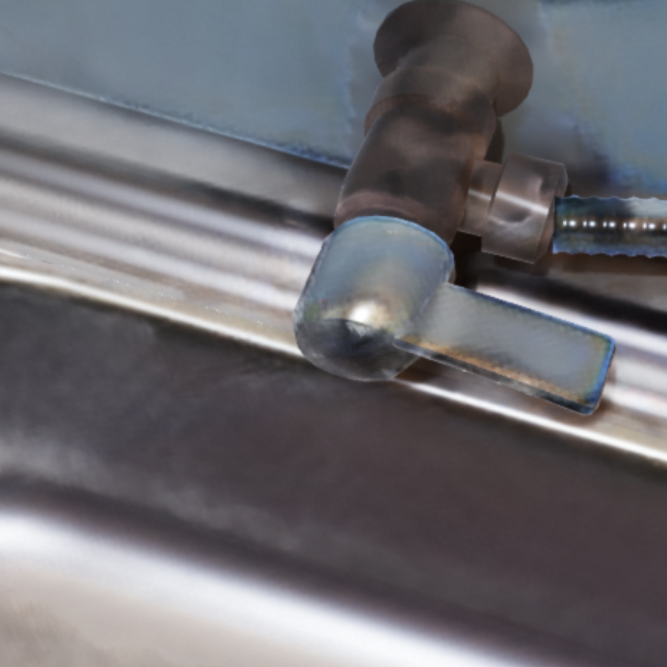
In this image, the depth of point 627,356 is roughly 43.9 cm.
The estimated distance from the chrome tap lever located at 349,319 to point 548,167 is 6.3 cm.
In camera coordinates, the chrome tap lever located at 349,319 has a depth of 36.5 cm.
Of point 548,167 and point 321,574, nearest the camera position is point 548,167.
